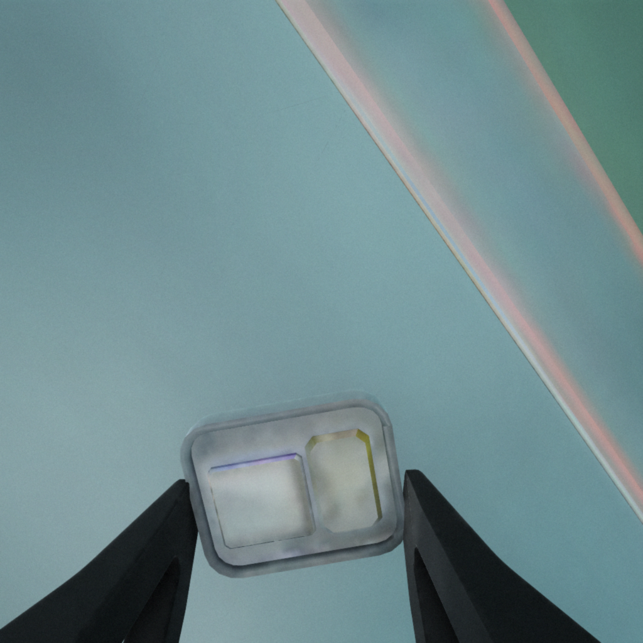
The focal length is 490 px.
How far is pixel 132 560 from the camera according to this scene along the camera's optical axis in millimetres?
75

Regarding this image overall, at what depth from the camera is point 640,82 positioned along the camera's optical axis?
126 mm

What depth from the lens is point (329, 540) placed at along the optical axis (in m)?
0.107

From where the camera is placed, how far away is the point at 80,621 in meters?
0.062

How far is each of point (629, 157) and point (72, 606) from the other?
15.5cm

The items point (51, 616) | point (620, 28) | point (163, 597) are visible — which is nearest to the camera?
point (51, 616)

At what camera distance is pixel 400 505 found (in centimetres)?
10.4

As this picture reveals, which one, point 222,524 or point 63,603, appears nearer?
point 63,603

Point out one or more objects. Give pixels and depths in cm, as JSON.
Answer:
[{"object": "small grey case", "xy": [285, 491], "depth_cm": 10.3}]

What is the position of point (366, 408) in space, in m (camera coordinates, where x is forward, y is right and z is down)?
(0.101, 0.009, 0.018)

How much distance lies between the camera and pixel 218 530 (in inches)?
4.17

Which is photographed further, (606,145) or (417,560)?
(606,145)

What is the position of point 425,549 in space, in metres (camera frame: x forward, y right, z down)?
(0.084, 0.018, 0.039)

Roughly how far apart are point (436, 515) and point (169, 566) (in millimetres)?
52

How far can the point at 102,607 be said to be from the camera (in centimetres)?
6.5

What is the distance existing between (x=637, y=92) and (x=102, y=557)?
0.157 m

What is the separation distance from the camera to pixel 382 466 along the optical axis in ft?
0.340

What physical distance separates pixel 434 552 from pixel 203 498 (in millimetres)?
50
